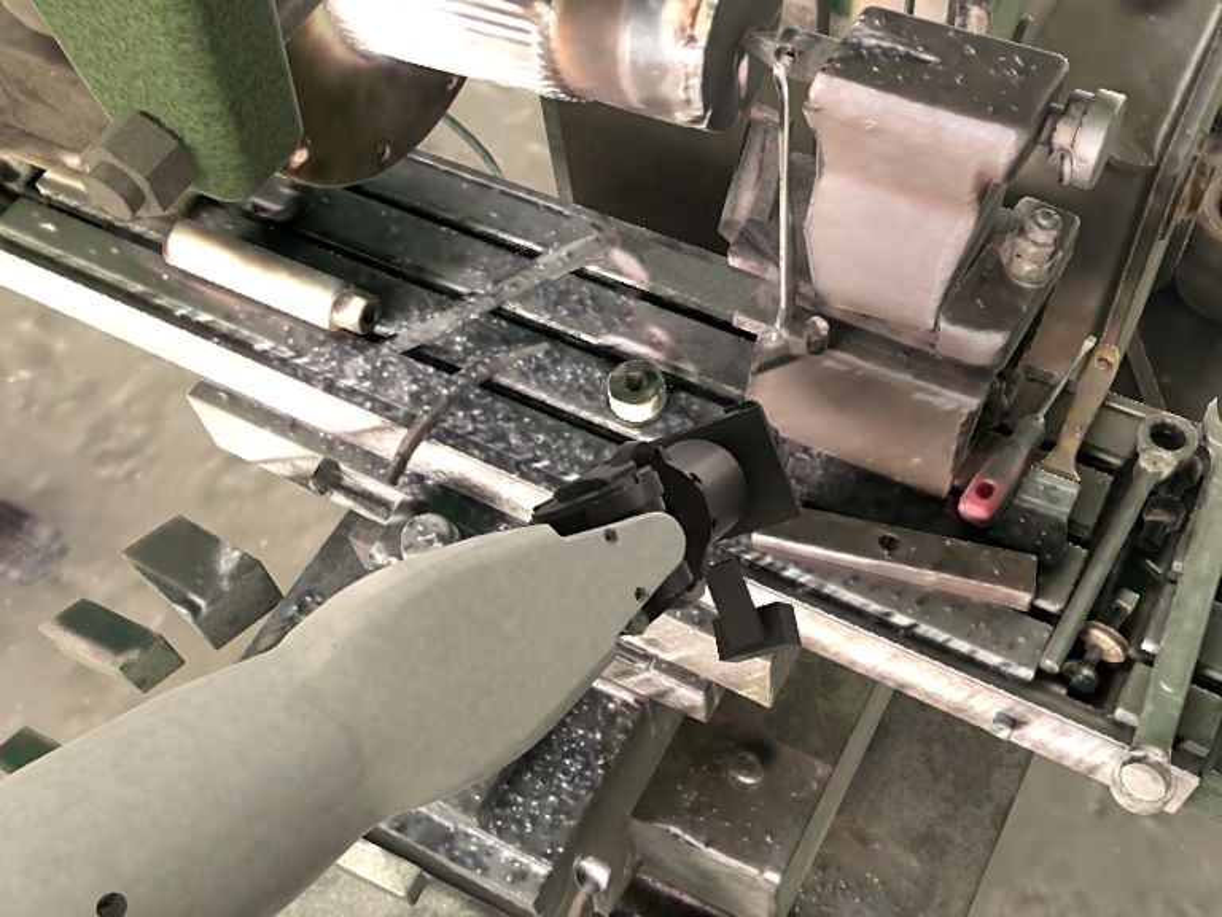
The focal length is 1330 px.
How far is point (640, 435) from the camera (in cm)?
95.9
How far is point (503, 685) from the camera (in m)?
0.558
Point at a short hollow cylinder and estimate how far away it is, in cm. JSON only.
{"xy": [634, 409], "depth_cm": 93.9}
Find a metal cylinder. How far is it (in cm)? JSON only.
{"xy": [221, 249], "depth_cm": 104.4}
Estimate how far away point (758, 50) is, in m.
0.766
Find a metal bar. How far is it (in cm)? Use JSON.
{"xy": [906, 558], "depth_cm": 85.9}
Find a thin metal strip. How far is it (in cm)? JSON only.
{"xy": [572, 260], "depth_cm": 104.7}
